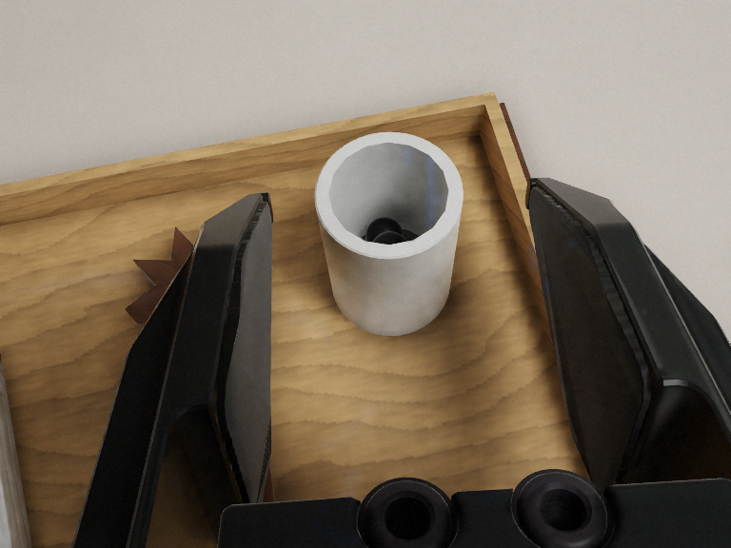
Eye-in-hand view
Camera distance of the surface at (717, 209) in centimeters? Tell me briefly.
The surface at (717, 209) appears at a camera distance of 15.8 centimeters.
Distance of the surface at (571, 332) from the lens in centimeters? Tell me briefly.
Along the camera's viewing axis, the surface at (571, 332) is 10.3 centimeters out.
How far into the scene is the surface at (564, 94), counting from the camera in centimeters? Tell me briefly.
The surface at (564, 94) sits 17.3 centimeters from the camera.
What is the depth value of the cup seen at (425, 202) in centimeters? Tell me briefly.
In camera coordinates, the cup seen at (425, 202) has a depth of 13.4 centimeters.
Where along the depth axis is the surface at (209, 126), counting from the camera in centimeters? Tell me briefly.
The range from the camera to the surface at (209, 126) is 17.4 centimeters.
